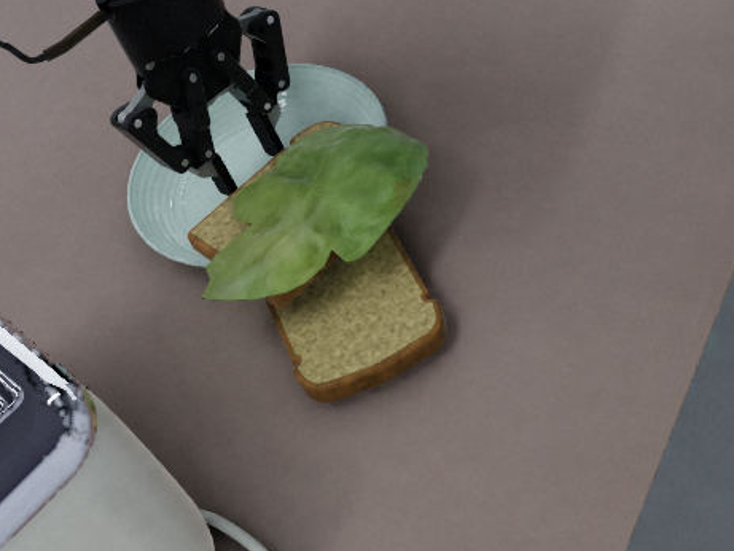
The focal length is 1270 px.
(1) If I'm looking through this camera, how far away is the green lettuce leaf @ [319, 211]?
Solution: 82.6 centimetres
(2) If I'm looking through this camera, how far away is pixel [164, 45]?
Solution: 80.8 centimetres
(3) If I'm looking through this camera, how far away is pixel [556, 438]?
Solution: 74.6 centimetres
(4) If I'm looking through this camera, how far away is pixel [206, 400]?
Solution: 83.1 centimetres
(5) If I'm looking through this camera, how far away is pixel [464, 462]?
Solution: 75.3 centimetres
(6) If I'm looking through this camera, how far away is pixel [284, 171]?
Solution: 86.5 centimetres
